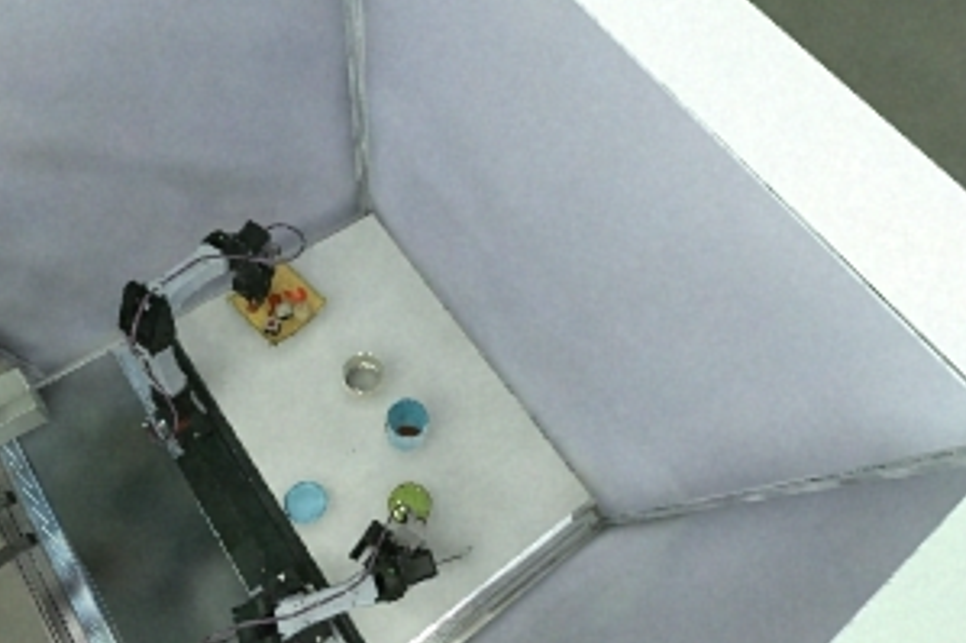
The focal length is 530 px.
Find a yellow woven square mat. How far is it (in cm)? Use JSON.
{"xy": [240, 305], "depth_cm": 153.7}
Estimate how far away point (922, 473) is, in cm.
59.2
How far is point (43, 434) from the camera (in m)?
1.384
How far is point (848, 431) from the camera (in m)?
0.691
